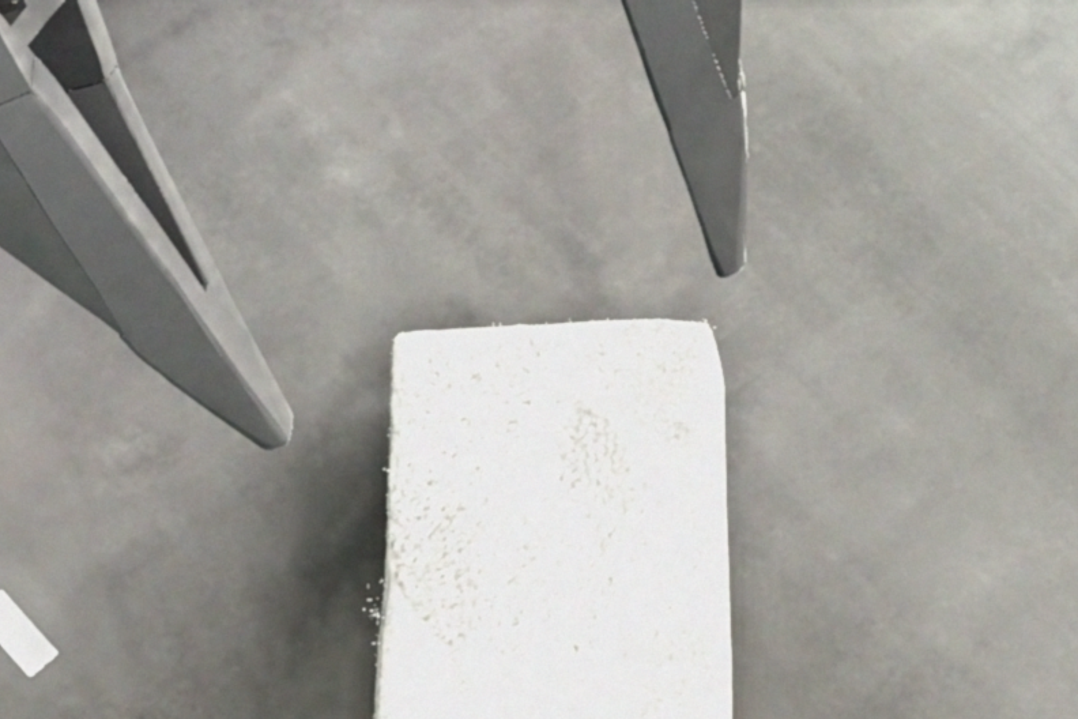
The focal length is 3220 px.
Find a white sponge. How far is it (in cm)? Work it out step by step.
Position in the image: (610, 613)
Opposite edges: (386, 551), (726, 551)
Size in the image = 726 - 386 = 340 px
True size ≈ 5.9 cm
Depth = focal length * true size / size in the image = 3220 * 5.9 / 340 = 55.9 cm
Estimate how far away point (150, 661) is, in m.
0.586
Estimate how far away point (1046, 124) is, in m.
0.612
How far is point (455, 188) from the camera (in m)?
0.622
